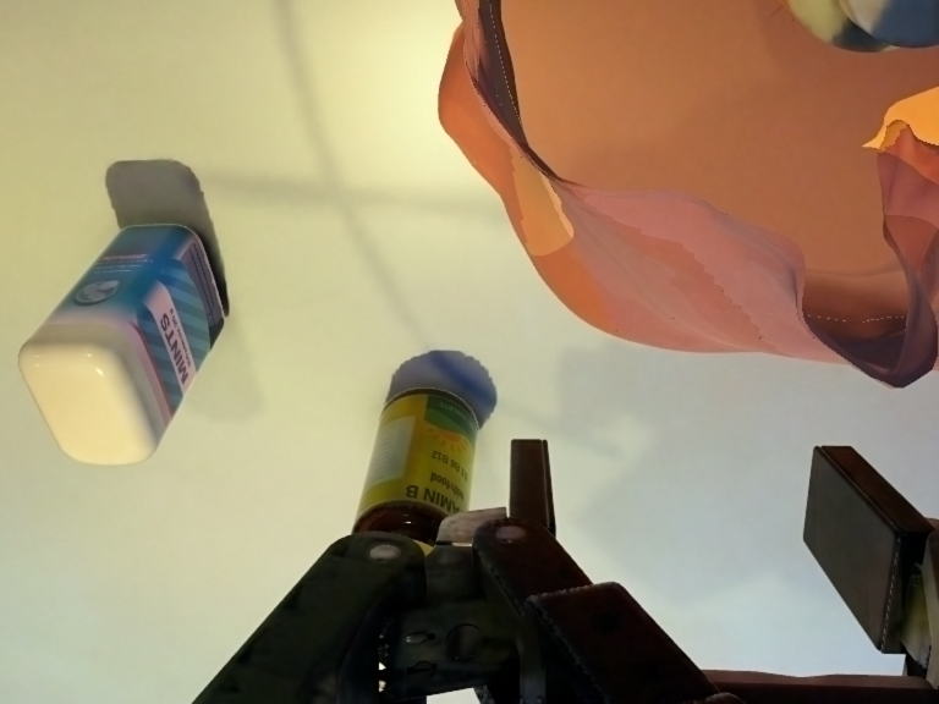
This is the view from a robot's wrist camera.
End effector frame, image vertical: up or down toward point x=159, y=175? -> Up
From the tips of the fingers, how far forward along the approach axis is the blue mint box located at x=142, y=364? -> 12.8 centimeters
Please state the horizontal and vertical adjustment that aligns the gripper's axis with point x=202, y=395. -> 18.8 centimeters left, then 6.4 centimeters down
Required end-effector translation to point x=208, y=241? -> 16.6 centimeters left, then 1.9 centimeters up, then 20.0 centimeters forward
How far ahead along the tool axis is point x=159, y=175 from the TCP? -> 18.9 centimeters
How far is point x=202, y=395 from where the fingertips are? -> 30.6 centimeters
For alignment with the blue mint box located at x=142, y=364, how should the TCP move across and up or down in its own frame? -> 16.8 centimeters left, then 1.6 centimeters down
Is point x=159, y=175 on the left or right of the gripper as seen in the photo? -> Left
